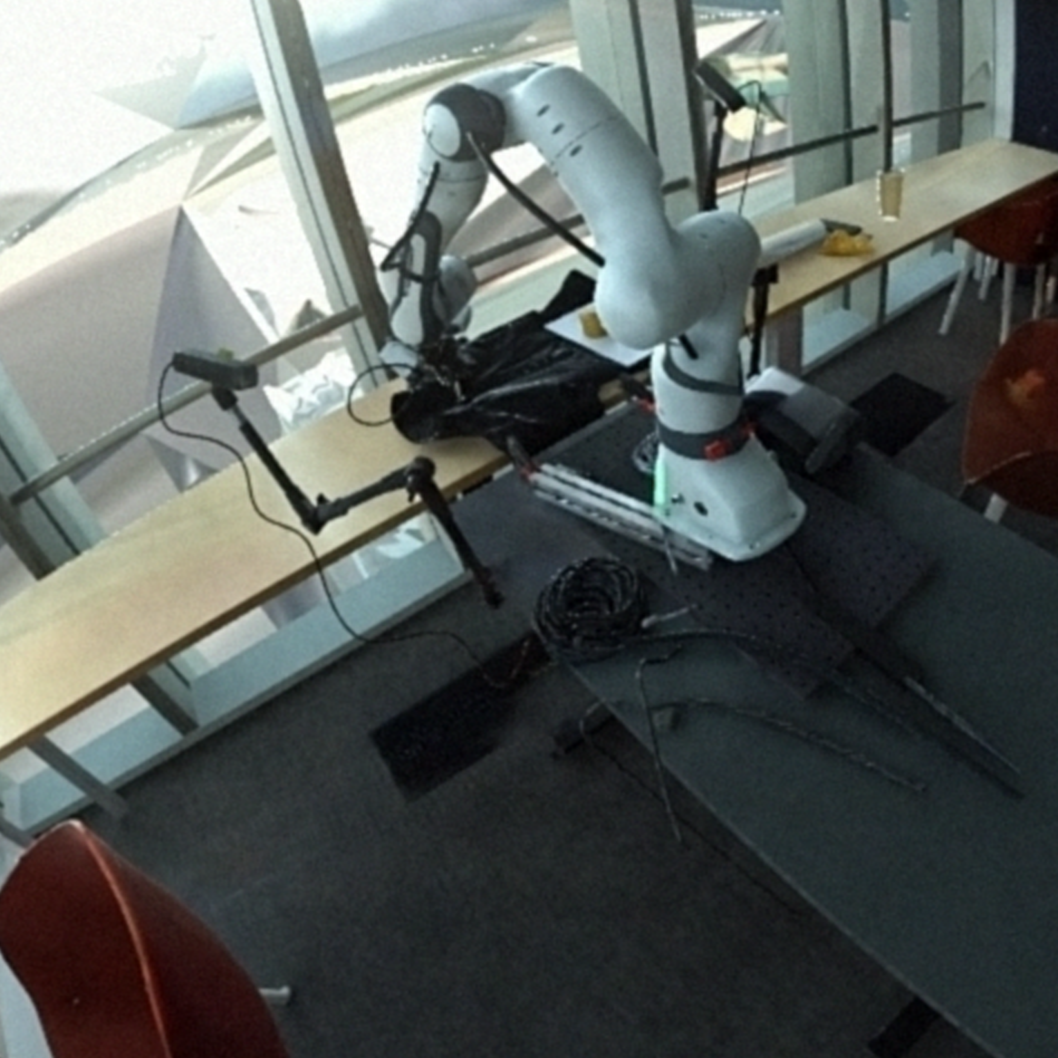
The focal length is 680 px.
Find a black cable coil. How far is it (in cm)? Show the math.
Position in the image: (603, 568)
Edge pixels: (540, 636), (642, 584)
Apparent size = √((642 − 540)² + (636 − 584)²) = 114 px
Real size ≈ 15.4 cm
Distance from the camera = focal length × real size / apparent size = 680 × 15.4 / 114 = 91.9 cm
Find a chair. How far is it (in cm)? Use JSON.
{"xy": [188, 1025], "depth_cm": 49.5}
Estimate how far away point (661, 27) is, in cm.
159.1
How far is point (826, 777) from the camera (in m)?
0.670
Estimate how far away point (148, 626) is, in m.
1.001
